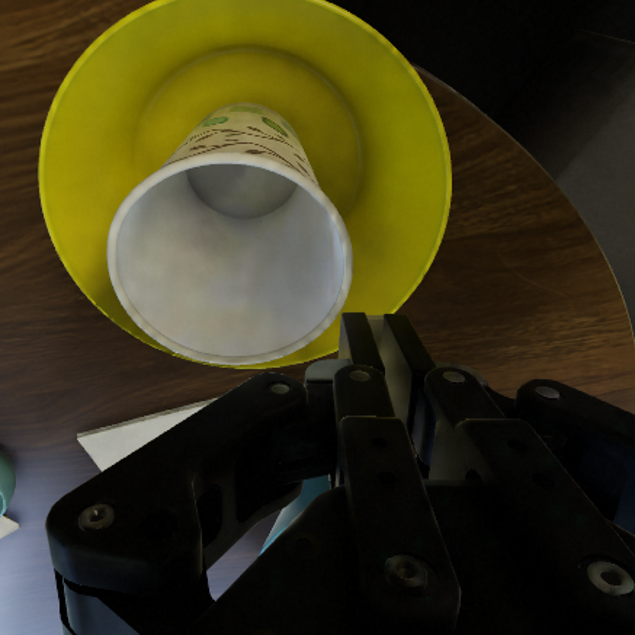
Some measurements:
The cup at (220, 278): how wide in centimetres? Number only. 8.3
